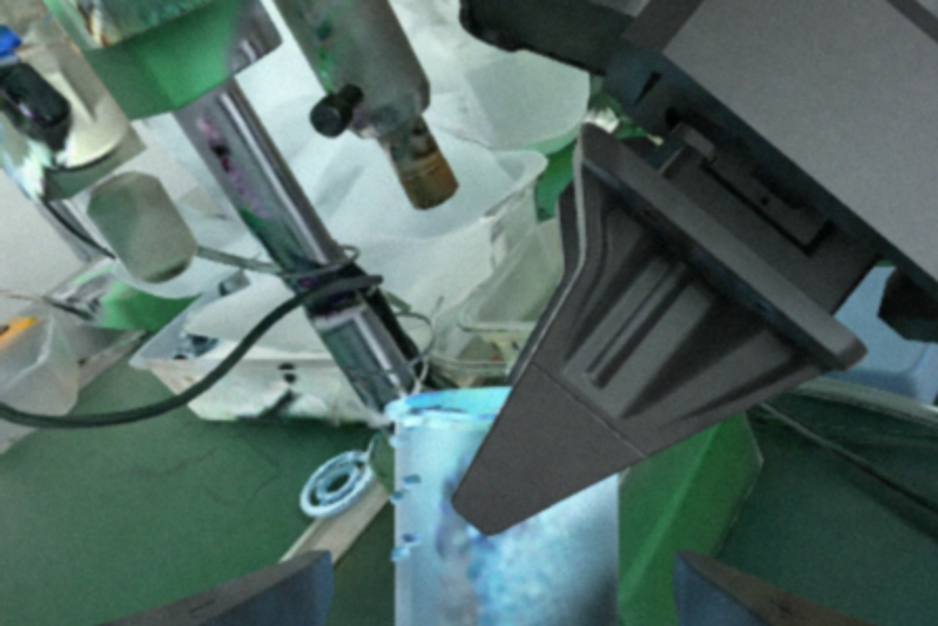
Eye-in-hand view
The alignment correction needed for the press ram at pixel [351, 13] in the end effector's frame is 5.2 cm to the left and 12.4 cm up.
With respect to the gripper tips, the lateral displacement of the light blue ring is 13.1 cm to the left.
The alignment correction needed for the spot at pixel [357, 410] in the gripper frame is 11.4 cm to the left and 11.2 cm down.
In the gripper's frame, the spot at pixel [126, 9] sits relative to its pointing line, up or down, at 12.4 cm up.
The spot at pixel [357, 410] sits 39.6 cm from the gripper's fingertips.
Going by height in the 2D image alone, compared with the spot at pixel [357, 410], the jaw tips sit lower.
